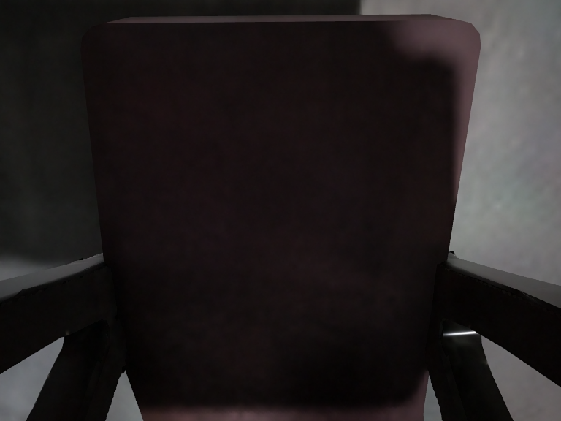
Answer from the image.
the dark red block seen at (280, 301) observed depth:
89 mm.
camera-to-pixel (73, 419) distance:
77 mm.
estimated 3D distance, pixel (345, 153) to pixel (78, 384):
54 mm.
